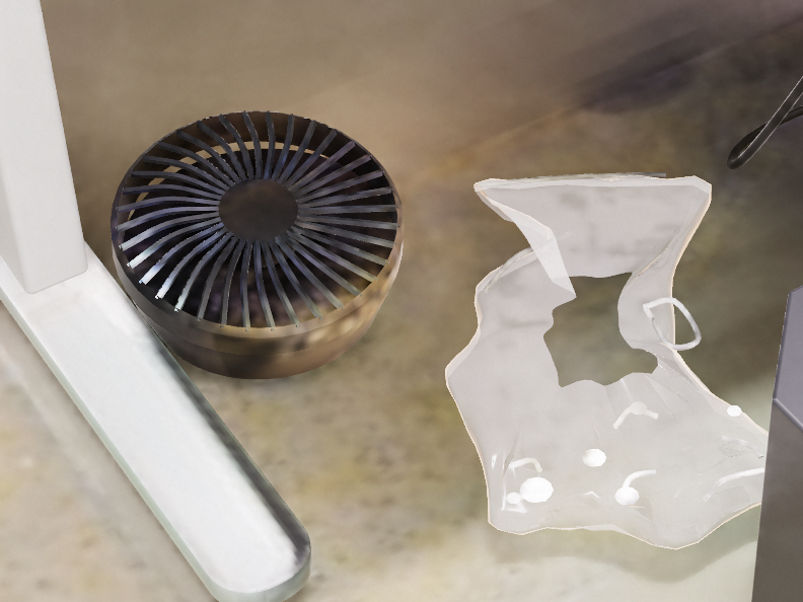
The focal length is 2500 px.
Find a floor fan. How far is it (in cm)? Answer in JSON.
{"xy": [310, 252], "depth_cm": 178.6}
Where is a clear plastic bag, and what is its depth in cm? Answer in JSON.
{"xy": [659, 464], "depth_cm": 166.0}
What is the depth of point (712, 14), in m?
2.054
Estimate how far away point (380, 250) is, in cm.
178.8
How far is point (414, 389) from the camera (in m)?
1.770
